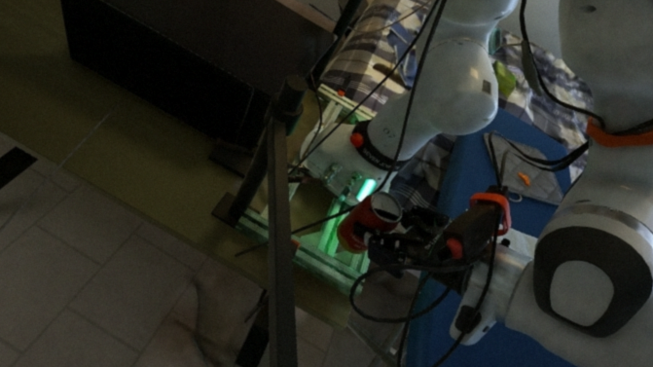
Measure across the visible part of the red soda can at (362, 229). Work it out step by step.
Actual size ≈ 12.1 cm
Edges: (344, 248), (395, 197)
Size in the image = sqrt((395 - 344)^2 + (248 - 197)^2) = 72 px
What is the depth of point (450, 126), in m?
0.529
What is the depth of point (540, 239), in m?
0.367
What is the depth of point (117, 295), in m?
1.280
